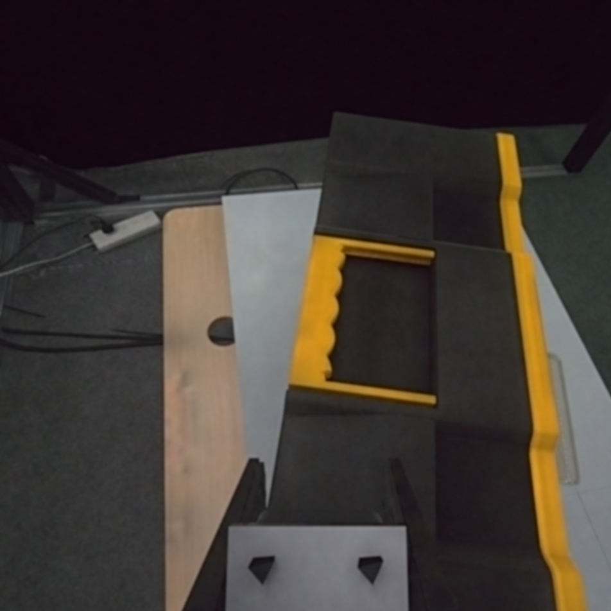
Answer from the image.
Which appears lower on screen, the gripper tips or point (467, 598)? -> Point (467, 598).
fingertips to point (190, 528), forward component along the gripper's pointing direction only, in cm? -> 27.6 centimetres.
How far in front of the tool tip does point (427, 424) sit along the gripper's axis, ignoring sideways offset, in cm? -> 6.4 centimetres.
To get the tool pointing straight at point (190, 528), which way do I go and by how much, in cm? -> Left by 15.8 centimetres, down by 24.8 centimetres.
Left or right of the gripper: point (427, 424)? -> Right.
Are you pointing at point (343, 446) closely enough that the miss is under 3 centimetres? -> Yep.
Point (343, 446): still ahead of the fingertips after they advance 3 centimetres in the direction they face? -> Yep.
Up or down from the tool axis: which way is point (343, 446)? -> Down.
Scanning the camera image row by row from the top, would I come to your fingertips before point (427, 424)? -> Nope.
